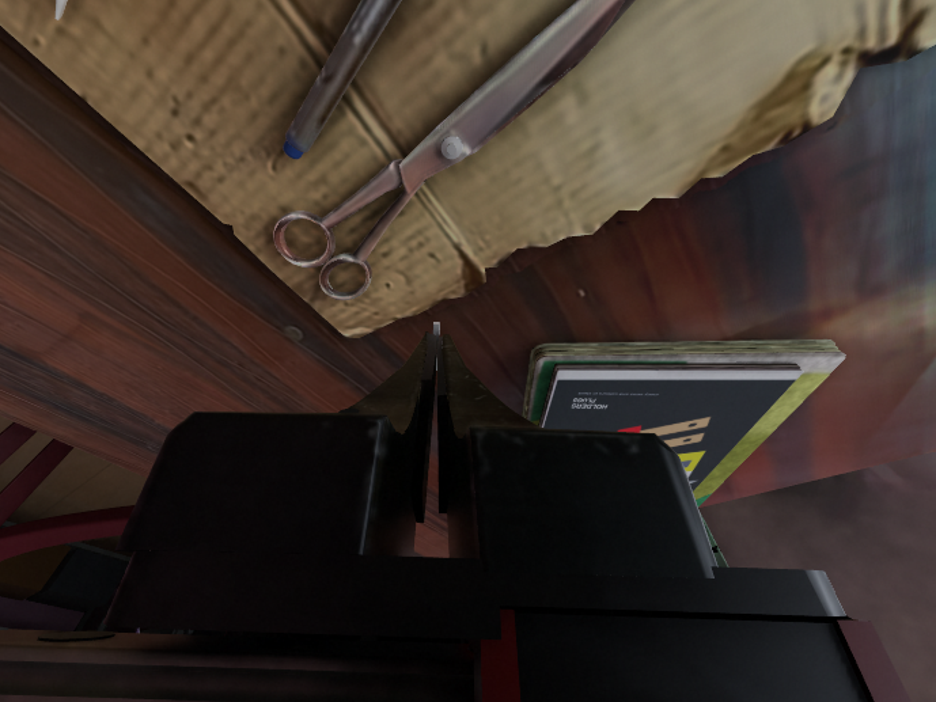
**the silver scissors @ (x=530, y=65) less than 0.13 m from the end effector fingertips
(yes/no)**
yes

**For alignment with the green catalogue booklet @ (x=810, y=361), what lateral step should the arm take? [meters]**
right: 0.211 m

**Measured only along the gripper's pointing direction, how far away from the fingertips is the green catalogue booklet? [meters]**
about 0.026 m

